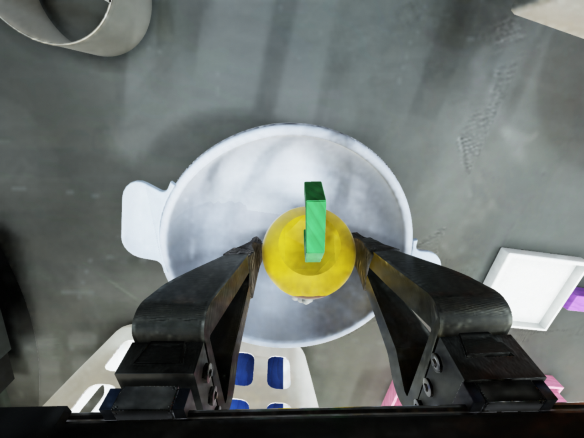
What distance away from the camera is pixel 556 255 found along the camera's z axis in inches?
7.80

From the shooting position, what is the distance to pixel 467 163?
173 millimetres

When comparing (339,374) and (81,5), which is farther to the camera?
(339,374)

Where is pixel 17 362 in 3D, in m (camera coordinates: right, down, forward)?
(-0.229, 0.119, 0.231)

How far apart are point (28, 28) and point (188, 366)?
0.155 m

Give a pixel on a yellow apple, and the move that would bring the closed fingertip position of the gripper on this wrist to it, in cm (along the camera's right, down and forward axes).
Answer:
(299, 251), offset (-0.5, 0.3, -2.7)

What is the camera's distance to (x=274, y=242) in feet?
0.415

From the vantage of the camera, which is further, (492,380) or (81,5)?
(81,5)

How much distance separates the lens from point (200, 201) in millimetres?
152

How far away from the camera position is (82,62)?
146 mm

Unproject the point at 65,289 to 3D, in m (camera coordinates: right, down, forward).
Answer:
(-0.165, 0.052, 0.202)

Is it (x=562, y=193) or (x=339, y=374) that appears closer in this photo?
(x=562, y=193)

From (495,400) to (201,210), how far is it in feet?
0.468

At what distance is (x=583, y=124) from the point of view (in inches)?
6.51

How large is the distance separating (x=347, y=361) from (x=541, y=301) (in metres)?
0.159

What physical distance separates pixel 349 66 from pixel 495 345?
14.1 centimetres

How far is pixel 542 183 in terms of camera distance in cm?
18.0

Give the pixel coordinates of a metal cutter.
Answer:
[119,39]

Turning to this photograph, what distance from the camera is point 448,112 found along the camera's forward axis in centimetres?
16.1
